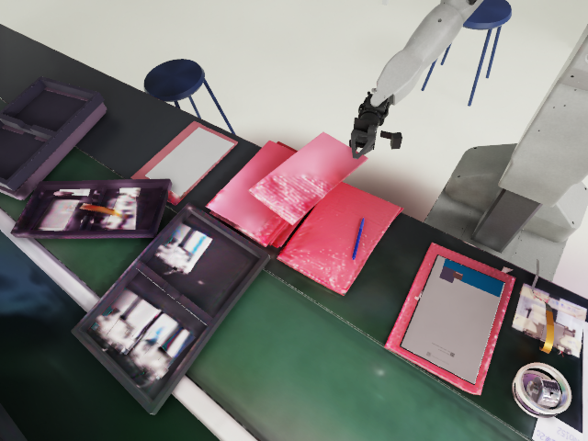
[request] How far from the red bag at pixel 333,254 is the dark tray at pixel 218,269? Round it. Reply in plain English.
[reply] 0.29 m or so.
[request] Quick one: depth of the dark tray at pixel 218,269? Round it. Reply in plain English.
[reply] About 0.91 m from the camera.
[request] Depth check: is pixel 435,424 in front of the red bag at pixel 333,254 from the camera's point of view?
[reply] yes
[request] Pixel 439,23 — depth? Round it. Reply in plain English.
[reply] I'd estimate 0.98 m.
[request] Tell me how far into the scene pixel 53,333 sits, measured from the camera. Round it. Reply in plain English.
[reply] Roughly 0.88 m from the viewpoint.
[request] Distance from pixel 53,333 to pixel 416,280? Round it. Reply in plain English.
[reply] 0.89 m
